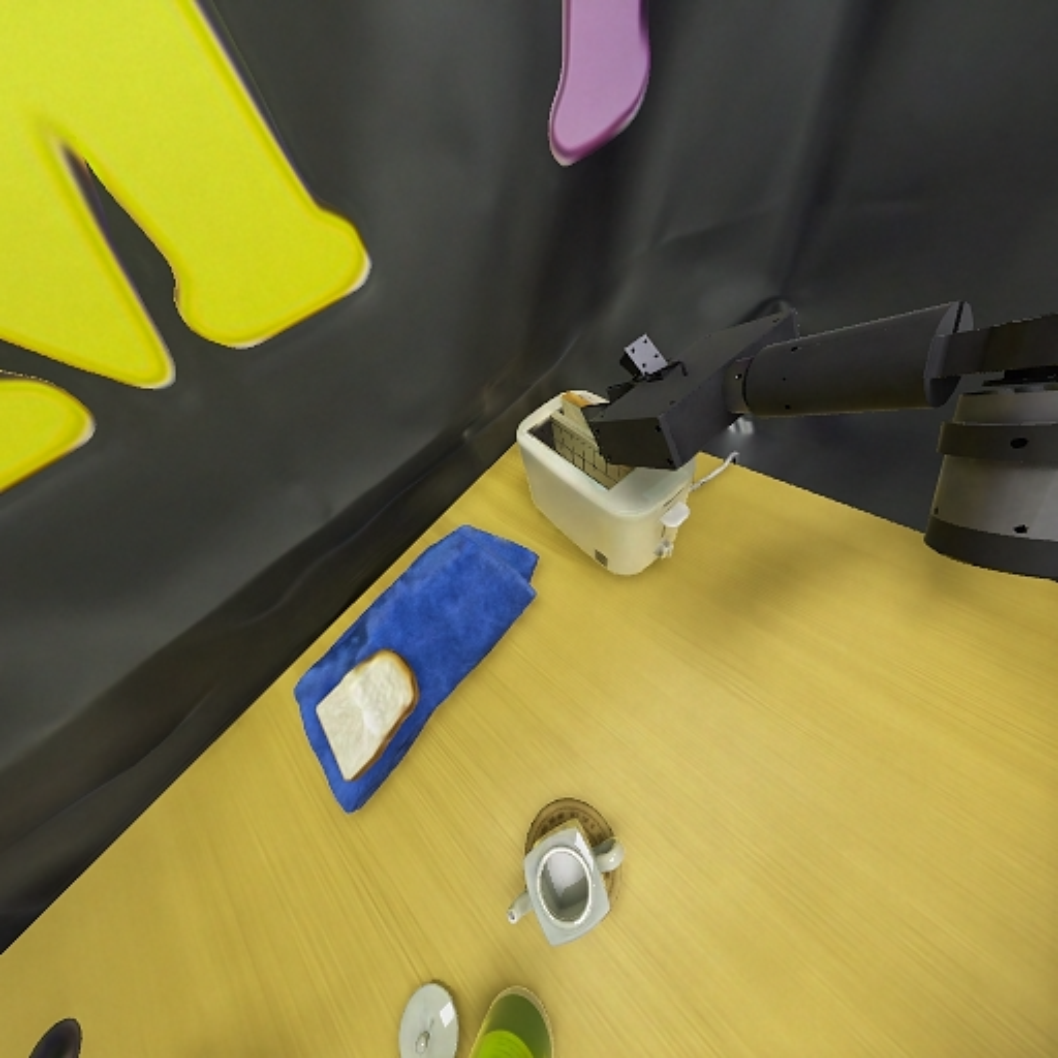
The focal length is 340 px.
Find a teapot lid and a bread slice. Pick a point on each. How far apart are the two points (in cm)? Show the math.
Teapot lid: at (428, 1028), depth ≈ 30.2 cm
Bread slice: at (356, 724), depth ≈ 41.3 cm
Difference in the image plane ≈ 24.0 cm
Depth difference = 41.3 - 30.2 = 11.1 cm
Total distance = sqrt(difference in the image plane^2 + depth difference^2) = sqrt(24.0^2 + 11.1^2) = 26.4 cm
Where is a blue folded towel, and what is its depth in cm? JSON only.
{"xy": [490, 571], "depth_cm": 50.6}
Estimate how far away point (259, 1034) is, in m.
0.327
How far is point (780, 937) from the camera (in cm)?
30.1
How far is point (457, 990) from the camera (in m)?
0.319
